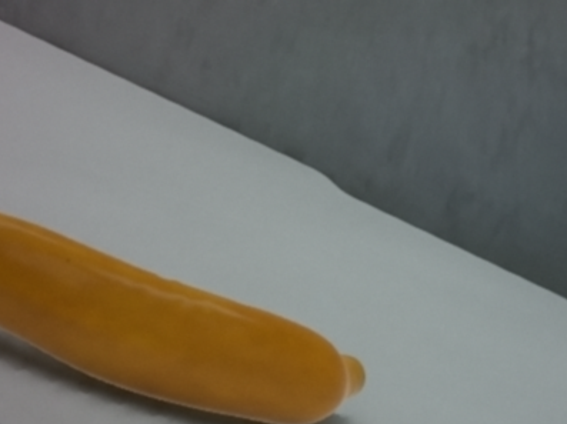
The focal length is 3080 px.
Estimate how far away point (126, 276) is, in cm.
101.9
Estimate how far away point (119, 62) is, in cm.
179.8
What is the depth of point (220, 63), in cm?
174.3
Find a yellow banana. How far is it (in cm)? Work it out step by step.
Location: (170, 343)
Opposite edges: (91, 376), (133, 265)
Apparent size = √((133 - 91)² + (376 - 265)²) = 119 px
Physical size ≈ 4.0 cm
Depth = focal length × physical size / apparent size = 3080 × 4.0 / 119 = 103.5 cm
